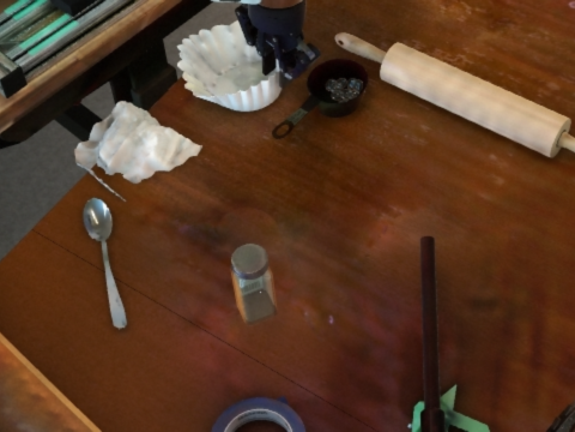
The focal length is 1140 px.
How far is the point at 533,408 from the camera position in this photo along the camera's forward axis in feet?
4.269

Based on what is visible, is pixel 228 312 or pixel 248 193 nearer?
pixel 228 312

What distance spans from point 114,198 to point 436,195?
0.429 metres

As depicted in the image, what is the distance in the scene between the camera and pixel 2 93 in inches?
66.64

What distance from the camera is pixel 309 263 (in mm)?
1443

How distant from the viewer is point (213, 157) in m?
1.558

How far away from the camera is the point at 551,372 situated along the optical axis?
1.327m

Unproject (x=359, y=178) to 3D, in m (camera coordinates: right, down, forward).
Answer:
(0.097, -0.050, 1.519)

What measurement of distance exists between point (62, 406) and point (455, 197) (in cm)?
56.4

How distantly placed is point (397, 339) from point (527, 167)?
318mm

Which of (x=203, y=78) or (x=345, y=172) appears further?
(x=203, y=78)

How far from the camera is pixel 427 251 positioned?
4.483 ft

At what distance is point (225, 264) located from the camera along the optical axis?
4.760ft

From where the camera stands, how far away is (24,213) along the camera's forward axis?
2.500 meters

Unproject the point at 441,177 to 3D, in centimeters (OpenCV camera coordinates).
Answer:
(20.5, -5.2, 151.1)

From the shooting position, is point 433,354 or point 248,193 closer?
point 433,354

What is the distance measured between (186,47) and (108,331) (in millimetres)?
445

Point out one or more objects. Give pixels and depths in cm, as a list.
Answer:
- black measuring cup (318, 78): 160.4 cm
- white crumpled paper towel (139, 159): 155.2 cm
- rolling pin (506, 118): 150.2 cm
- blue tape roll (234, 413): 129.8 cm
- metal spoon (102, 223): 150.0 cm
- glass spice jar (252, 306): 136.0 cm
